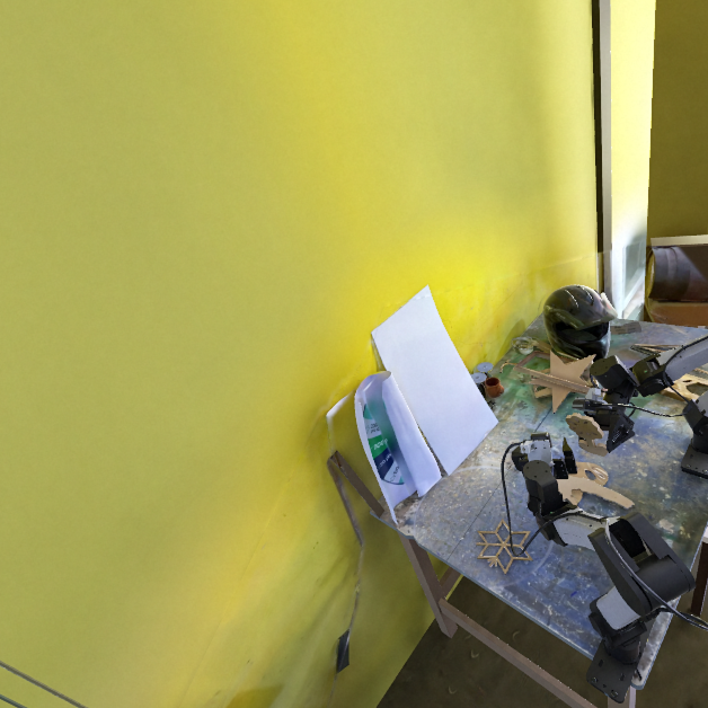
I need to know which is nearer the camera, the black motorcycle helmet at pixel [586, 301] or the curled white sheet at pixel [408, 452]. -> The curled white sheet is nearer the lens.
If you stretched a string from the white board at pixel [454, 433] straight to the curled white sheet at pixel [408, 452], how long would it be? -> Close to 0.2 m.
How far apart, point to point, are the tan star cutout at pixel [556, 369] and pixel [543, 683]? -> About 1.0 m, straight-line.
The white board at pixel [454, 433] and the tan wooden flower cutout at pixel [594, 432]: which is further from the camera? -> The white board sits farther back.
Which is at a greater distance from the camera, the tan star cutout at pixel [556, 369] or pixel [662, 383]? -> That's the tan star cutout at pixel [556, 369].
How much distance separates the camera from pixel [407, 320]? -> About 1.4 m from the camera.
